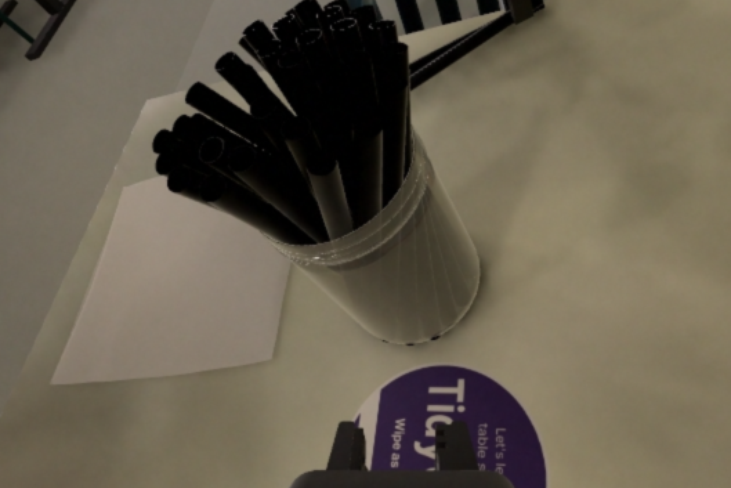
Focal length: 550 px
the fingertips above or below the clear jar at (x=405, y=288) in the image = below
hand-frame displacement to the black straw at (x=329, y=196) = left: 2.8 centimetres, up: 3.8 centimetres and forward: 9.6 centimetres
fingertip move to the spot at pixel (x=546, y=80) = right: 11.5 centimetres, up: 7.1 centimetres and forward: 34.1 centimetres
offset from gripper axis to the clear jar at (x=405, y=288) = right: 0.1 centimetres and down: 2.9 centimetres
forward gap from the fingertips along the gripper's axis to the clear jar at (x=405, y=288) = 16.1 centimetres
